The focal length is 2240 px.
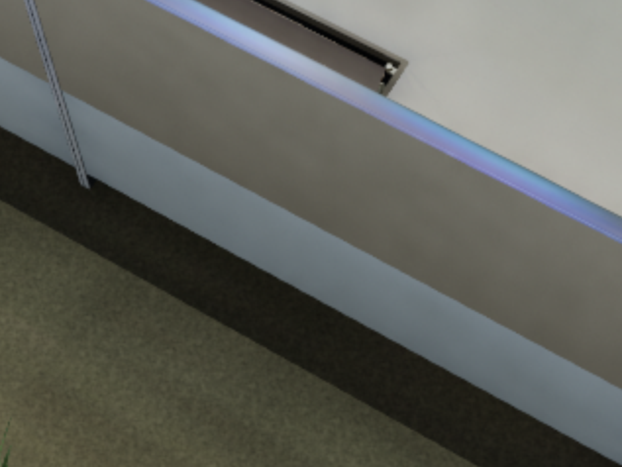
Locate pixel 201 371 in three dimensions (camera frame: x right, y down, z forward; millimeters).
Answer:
(-240, 302, 4897)

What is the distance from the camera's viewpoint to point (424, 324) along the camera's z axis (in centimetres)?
463.3

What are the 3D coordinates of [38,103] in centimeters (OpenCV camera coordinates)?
(-58.7, -28.1, 480.4)

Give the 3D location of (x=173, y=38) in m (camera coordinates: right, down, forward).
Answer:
(-0.252, -0.358, 4.102)

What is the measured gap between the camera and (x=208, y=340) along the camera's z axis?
16.165 feet

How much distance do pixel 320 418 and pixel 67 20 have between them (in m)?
1.084

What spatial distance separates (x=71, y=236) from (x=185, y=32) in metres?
1.107

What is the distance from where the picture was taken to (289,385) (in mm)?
4876

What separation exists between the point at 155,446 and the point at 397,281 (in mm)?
698

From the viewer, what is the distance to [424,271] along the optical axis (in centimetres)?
438.5

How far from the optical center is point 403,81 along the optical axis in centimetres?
423.4

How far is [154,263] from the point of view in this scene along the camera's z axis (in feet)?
16.429

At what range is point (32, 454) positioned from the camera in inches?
190.29

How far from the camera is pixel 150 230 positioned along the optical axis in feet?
16.542

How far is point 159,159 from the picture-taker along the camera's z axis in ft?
15.363
